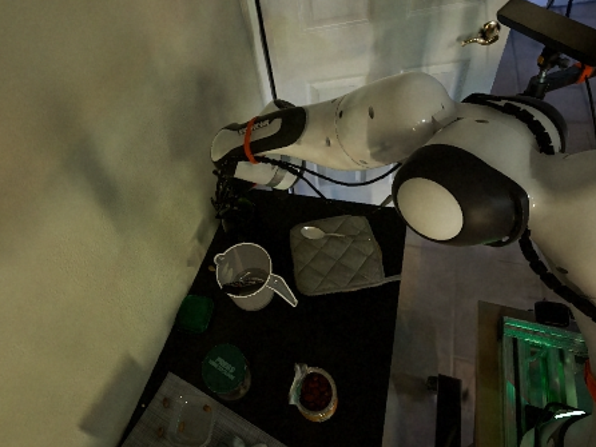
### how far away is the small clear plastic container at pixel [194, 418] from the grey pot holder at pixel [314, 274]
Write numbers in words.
four hundred two millimetres

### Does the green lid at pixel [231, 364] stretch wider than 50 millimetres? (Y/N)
Y

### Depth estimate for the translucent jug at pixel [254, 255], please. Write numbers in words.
nine hundred twenty-nine millimetres

